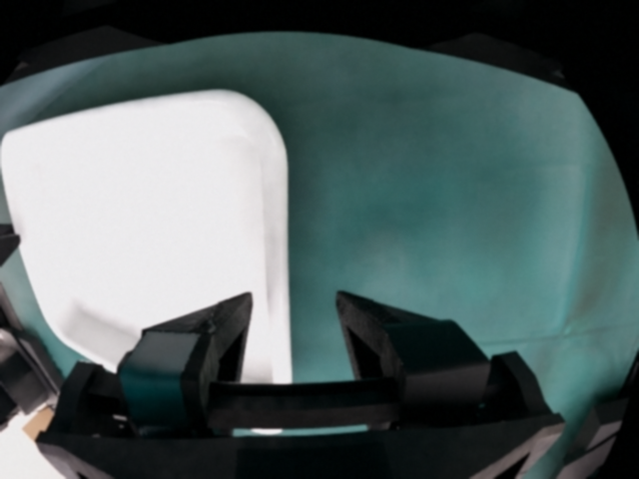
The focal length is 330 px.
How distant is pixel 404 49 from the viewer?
0.434 ft

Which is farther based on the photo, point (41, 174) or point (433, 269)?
point (41, 174)

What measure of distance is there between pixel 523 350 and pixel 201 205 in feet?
0.746

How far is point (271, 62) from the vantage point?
151mm

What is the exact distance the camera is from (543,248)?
0.486 ft

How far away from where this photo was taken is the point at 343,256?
0.183m

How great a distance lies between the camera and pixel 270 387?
83mm

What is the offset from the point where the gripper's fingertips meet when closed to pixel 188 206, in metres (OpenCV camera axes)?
(-0.071, -0.052, 0.031)

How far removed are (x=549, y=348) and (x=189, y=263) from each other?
0.253 metres

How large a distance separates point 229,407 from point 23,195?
0.306 metres

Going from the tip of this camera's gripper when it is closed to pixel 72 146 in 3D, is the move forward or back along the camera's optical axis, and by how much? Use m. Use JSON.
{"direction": "forward", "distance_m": 0.041}

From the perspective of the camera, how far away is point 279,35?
0.144 m

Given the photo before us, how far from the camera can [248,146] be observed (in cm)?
16.9

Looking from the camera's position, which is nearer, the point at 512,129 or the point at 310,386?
the point at 310,386

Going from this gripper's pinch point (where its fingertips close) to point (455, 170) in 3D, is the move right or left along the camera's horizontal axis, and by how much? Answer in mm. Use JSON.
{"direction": "right", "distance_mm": 80}

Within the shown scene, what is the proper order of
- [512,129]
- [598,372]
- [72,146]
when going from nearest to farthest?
1. [512,129]
2. [598,372]
3. [72,146]

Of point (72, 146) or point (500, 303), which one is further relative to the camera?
point (72, 146)

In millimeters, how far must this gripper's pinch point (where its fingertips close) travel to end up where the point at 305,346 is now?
69

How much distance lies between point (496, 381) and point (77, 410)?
12.5 centimetres

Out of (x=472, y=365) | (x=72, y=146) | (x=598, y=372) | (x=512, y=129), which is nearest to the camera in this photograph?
(x=472, y=365)

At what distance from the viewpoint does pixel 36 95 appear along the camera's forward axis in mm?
170

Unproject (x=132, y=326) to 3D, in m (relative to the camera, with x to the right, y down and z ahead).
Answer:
(-0.180, 0.084, 0.269)

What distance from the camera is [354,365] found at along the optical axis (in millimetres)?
135

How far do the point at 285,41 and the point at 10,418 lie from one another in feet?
2.467

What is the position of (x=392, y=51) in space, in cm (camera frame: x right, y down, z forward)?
(3.5, -9.0, 13.4)

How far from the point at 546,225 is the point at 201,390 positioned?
0.173 metres

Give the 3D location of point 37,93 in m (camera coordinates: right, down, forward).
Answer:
(-0.221, -0.115, 0.168)
